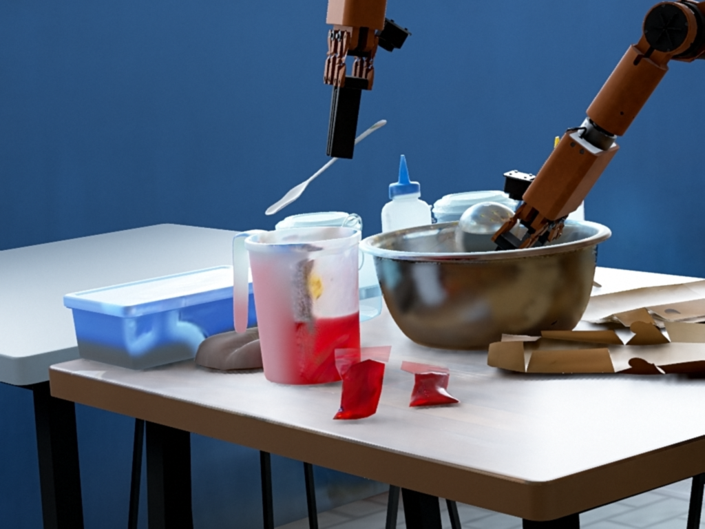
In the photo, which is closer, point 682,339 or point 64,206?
point 682,339

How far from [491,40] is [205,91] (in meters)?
0.736

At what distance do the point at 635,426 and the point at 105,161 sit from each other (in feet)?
5.959

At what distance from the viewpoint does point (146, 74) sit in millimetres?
3380

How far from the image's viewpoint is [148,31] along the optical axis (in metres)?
3.377

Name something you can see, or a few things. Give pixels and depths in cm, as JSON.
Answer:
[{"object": "flattened cardboard box", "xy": [558, 352], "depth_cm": 187.3}, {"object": "red sachet", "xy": [367, 381], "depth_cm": 174.7}, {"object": "blue plastic storage box", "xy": [177, 335], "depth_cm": 203.9}]

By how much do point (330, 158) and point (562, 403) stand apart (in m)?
1.968

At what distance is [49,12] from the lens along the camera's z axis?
323.7 cm

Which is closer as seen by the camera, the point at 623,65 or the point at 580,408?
the point at 580,408

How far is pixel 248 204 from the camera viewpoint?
11.672ft

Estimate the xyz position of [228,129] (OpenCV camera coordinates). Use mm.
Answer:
(-216, -234, 3513)

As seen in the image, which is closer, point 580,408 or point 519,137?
point 580,408

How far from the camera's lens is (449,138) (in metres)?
3.900

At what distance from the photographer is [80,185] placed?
3303mm

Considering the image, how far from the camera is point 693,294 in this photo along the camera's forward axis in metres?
2.204

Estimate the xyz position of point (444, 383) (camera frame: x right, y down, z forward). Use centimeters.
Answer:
(8.3, 10.7, 181.2)

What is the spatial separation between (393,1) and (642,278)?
153.4 centimetres

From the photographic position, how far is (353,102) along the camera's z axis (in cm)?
190.7
